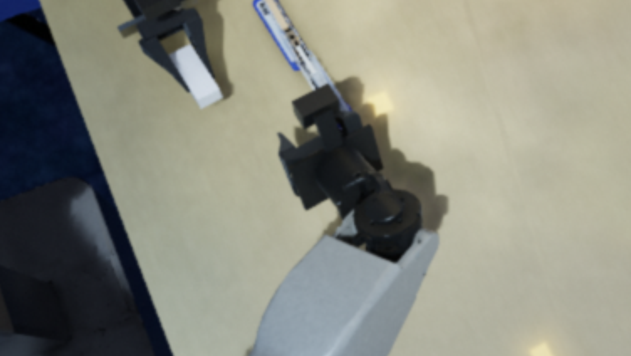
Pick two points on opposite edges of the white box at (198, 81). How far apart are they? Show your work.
Actual size ≈ 7.8 cm
Opposite edges: (179, 50), (212, 102)
Size in pixels = √((212 − 179)² + (102 − 50)²) = 62 px
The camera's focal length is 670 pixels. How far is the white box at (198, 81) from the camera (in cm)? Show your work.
Distance from the camera = focal length × actual size / size in pixels = 670 × 7.8 / 62 = 84.3 cm
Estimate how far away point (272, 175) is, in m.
0.89
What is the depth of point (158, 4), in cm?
73.1
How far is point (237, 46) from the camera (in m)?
0.94
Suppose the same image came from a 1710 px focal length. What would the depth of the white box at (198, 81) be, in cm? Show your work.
Distance from the camera = focal length × actual size / size in pixels = 1710 × 7.8 / 62 = 215.1 cm
